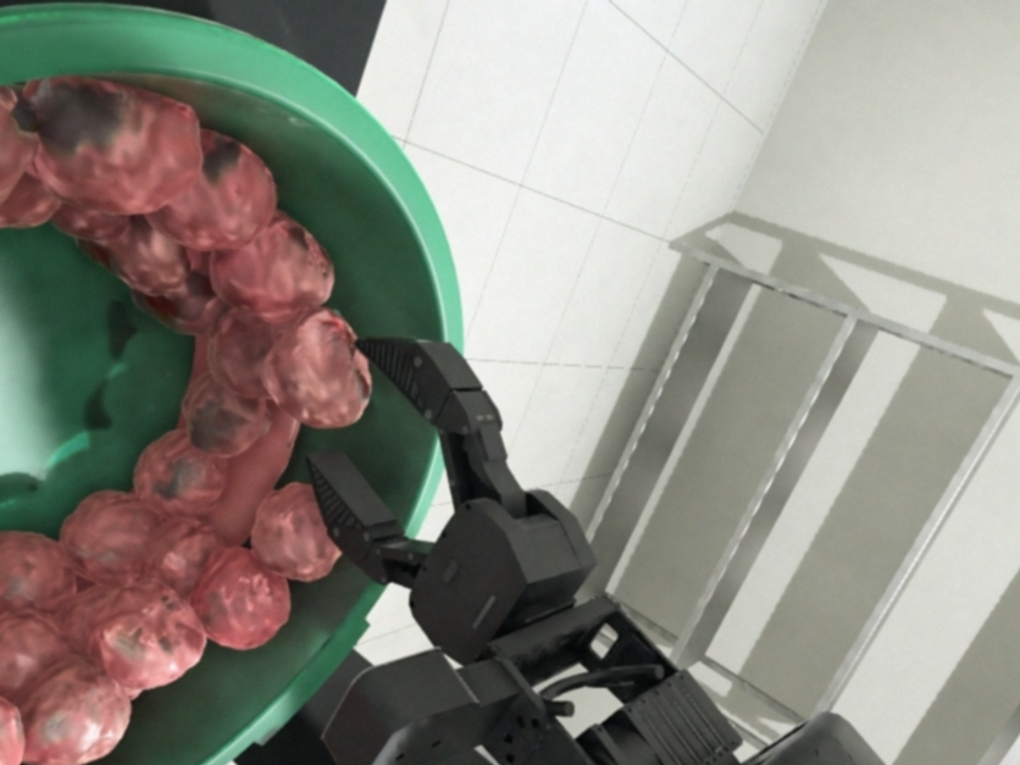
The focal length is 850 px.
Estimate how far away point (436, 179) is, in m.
1.87
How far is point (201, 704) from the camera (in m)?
0.55
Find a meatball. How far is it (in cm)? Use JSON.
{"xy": [316, 361], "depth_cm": 48.1}
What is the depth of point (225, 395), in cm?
53.8
